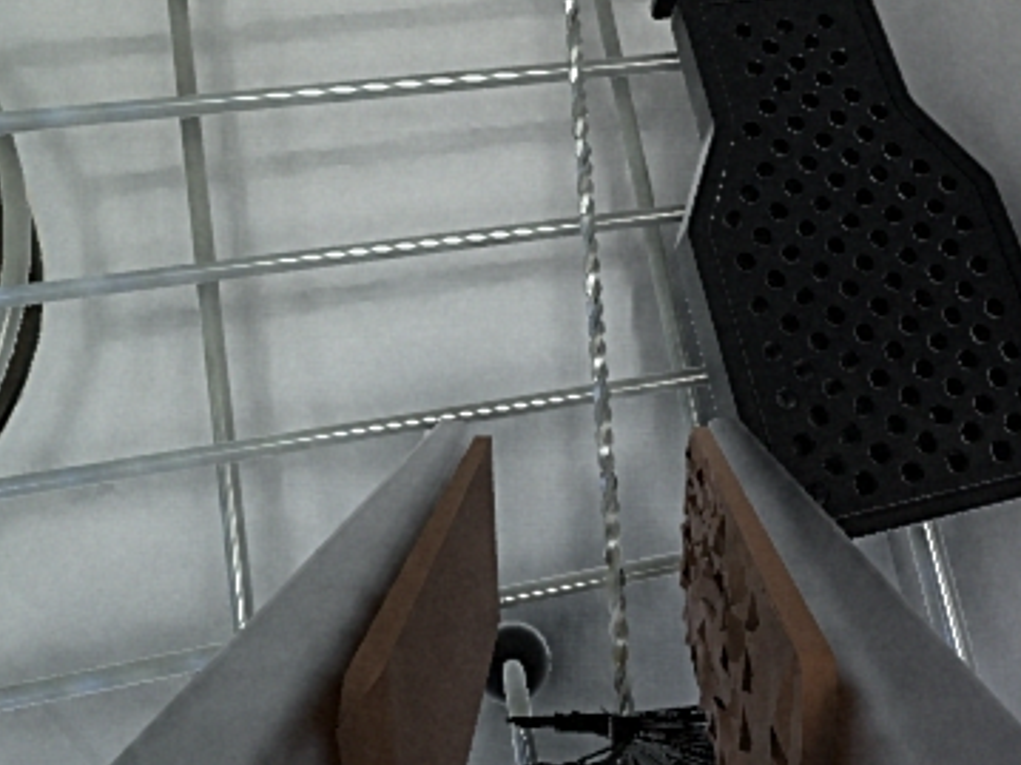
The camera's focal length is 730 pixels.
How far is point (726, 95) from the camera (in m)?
0.114
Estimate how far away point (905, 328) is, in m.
0.113
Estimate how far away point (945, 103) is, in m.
0.130
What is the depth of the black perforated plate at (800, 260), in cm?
11.9
